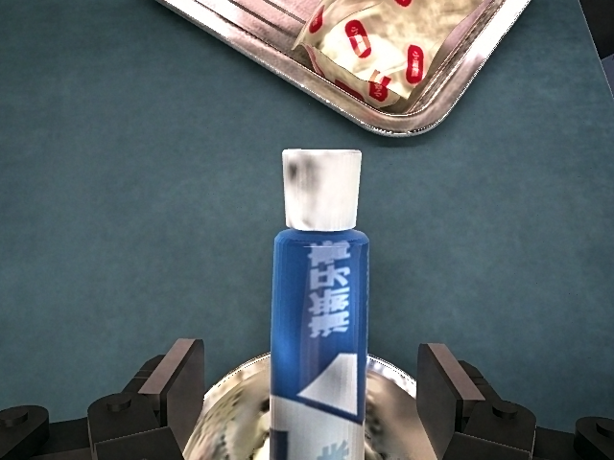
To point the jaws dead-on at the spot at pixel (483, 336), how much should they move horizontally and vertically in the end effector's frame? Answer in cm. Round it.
You'd move 9 centimetres to the right and 3 centimetres down.

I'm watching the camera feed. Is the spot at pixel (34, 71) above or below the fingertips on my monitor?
The spot at pixel (34, 71) appears above the fingertips in the frame.

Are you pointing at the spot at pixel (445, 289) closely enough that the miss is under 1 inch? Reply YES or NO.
NO

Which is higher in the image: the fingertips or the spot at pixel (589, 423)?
In the image, the fingertips appear higher than the spot at pixel (589, 423).

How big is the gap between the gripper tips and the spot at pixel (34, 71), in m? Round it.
About 0.27 metres from the spot at pixel (34, 71).

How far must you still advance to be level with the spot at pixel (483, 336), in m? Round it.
0.10 metres from the fingertips.

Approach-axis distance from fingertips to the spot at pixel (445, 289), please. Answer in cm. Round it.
Close to 12 centimetres.

